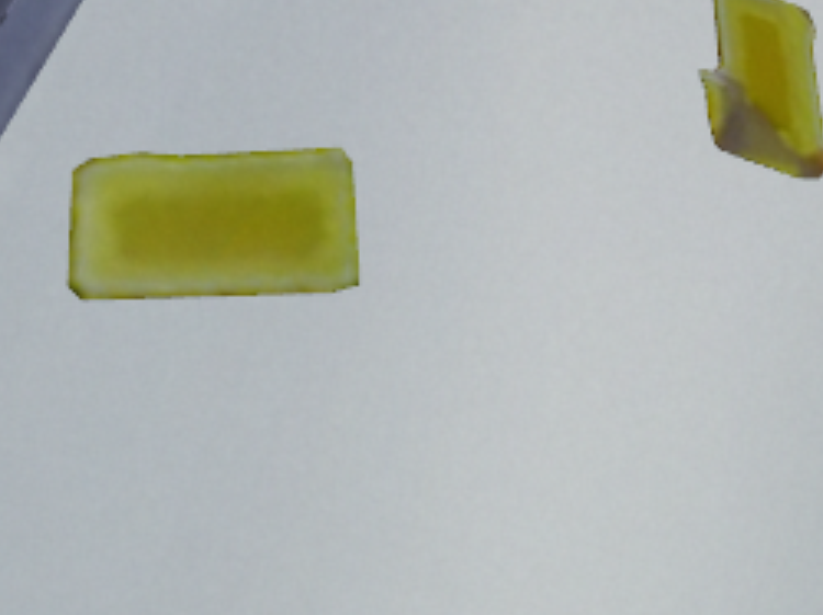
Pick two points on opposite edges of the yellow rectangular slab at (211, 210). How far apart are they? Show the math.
Physical span ≈ 2.1 cm
Edge pixels: (210, 154), (213, 295)
Span in pixels = √((213 - 210)² + (295 - 154)²) = 141 px
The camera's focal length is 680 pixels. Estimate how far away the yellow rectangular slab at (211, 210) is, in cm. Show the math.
Depth = focal length · physical span / span in pixels = 680 · 2.1 / 141 = 10.1 cm
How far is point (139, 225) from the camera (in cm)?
9.0
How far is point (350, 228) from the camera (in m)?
0.10
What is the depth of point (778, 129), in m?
0.13
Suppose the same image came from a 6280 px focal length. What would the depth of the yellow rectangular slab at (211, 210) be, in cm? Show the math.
Depth = focal length · physical span / span in pixels = 6280 · 2.1 / 141 = 93.5 cm
